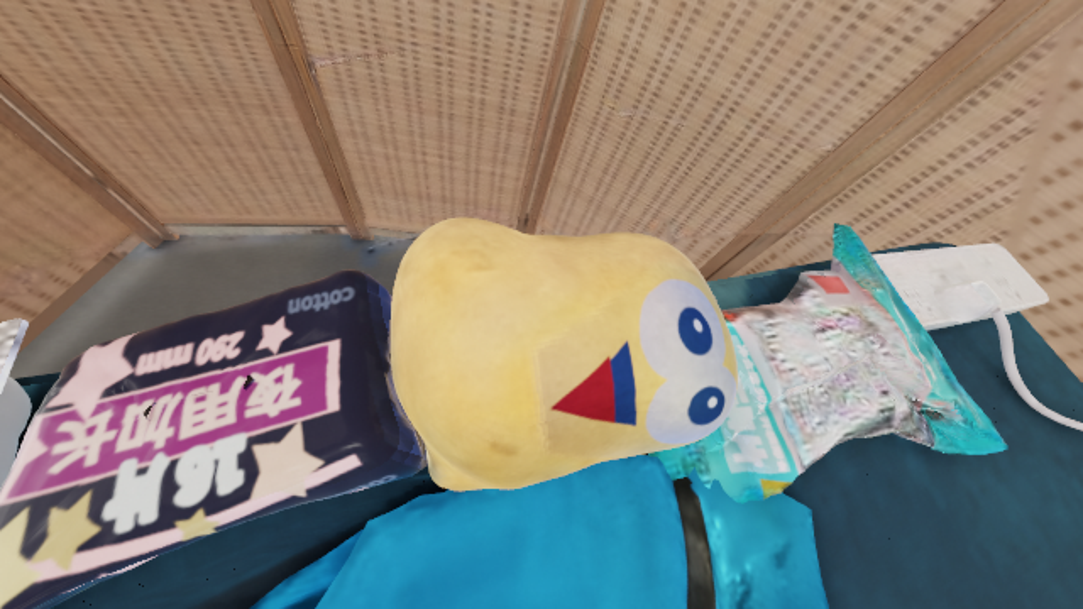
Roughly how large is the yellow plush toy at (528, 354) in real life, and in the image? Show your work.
Actual span ~ 13.4 cm
Endpoints: (391, 354), (736, 354)
Apparent span = 736 - 391 = 345 px
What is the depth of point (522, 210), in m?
1.004
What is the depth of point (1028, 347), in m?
0.332
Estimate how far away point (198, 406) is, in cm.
12.7
